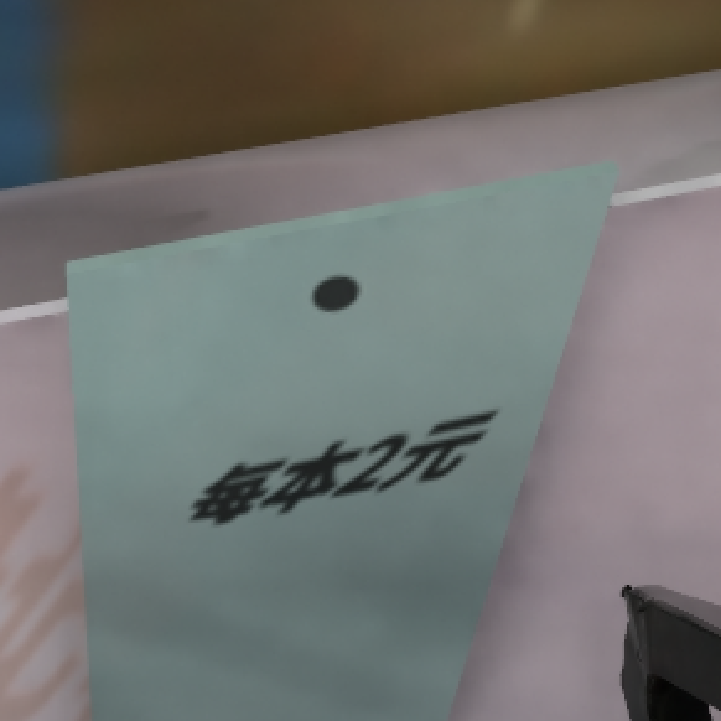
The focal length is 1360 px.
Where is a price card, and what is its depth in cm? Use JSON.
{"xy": [325, 536], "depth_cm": 19.1}
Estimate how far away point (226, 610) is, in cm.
20.1
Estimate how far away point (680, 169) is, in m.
0.163
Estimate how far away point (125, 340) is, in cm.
15.6
